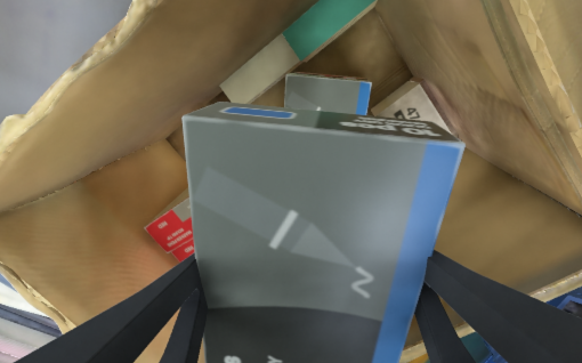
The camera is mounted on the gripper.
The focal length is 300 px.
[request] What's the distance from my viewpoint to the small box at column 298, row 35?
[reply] approximately 303 millimeters
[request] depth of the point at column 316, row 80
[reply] approximately 273 millimeters
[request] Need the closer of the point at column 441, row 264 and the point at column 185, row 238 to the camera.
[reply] the point at column 441, row 264
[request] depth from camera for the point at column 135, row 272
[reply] approximately 267 millimeters
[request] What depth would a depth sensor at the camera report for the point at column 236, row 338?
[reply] approximately 117 millimeters
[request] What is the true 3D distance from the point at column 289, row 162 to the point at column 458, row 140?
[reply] approximately 46 millimeters
